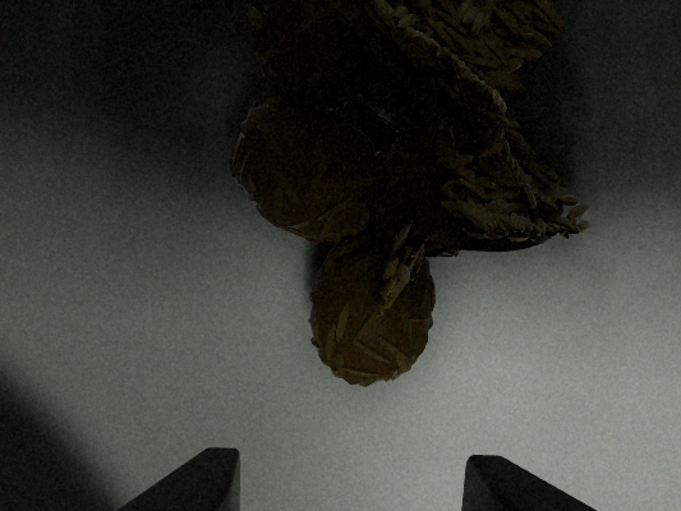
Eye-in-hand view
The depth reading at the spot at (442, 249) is 14.9 cm.
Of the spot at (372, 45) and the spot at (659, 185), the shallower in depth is the spot at (372, 45).
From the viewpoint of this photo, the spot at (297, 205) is 14.3 cm away.
